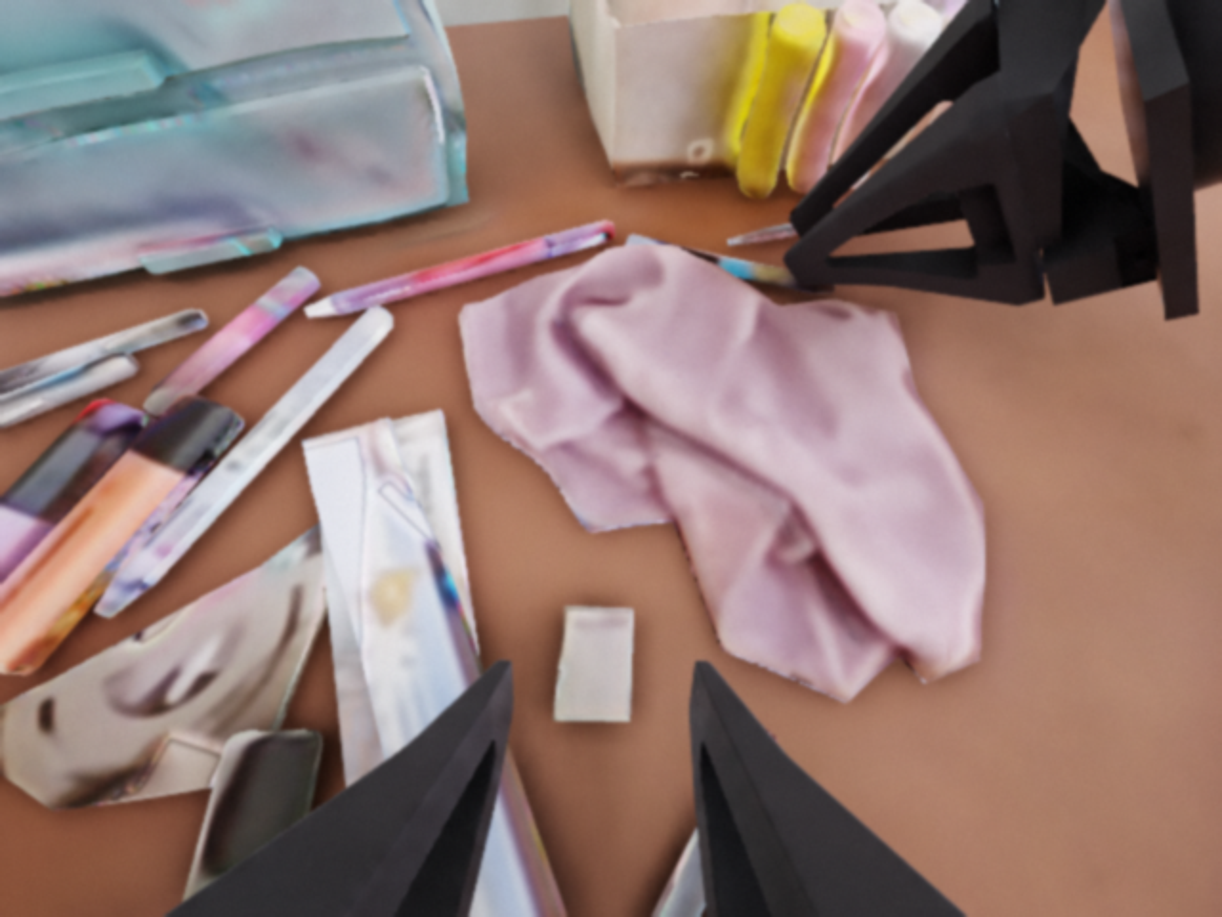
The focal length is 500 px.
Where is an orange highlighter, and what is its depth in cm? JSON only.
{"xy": [65, 595], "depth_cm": 15.3}
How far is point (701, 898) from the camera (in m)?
0.12
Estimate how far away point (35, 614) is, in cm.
14.9
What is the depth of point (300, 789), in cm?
13.4
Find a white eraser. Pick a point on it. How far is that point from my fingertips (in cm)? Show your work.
Where the fingertips would meet: at (602, 682), depth ≈ 10.7 cm
White eraser: at (602, 631), depth ≈ 14.6 cm
Forward = object depth − fingertip depth = 14.6 − 10.7 = 3.9 cm
Right of the fingertips ≈ -0.1 cm
Down from the fingertips ≈ 0.3 cm
Straight-line distance = √(forward² + right² + down²) = √(3.9² + (-0.1)² + 0.3²) = 3.9 cm
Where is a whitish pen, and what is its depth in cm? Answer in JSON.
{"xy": [317, 381], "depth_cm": 18.8}
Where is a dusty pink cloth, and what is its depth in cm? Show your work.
Pixel: (621, 367)
Edges: (631, 244), (841, 701)
Apparent size = √((841 − 631)² + (701 − 244)²) = 503 px
Real size ≈ 18.3 cm
Depth = focal length × real size / apparent size = 500 × 18.3 / 503 = 18.2 cm
